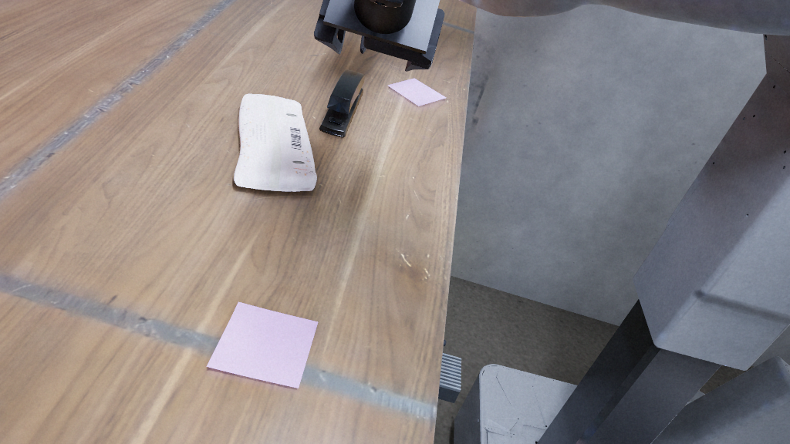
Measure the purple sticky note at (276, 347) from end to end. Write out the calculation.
True size ≈ 7.6 cm
Opposite edges: (223, 334), (307, 355)
Size in the image = √((307 − 223)² + (355 − 334)²) = 87 px
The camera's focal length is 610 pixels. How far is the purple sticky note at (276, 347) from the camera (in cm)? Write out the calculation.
Distance = focal length × true size / size in the image = 610 × 7.6 / 87 = 53.3 cm
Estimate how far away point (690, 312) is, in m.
0.884
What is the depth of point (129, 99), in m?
0.796
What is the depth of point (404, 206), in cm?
77.1
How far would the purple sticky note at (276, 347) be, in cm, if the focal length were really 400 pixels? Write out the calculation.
Distance = focal length × true size / size in the image = 400 × 7.6 / 87 = 34.9 cm
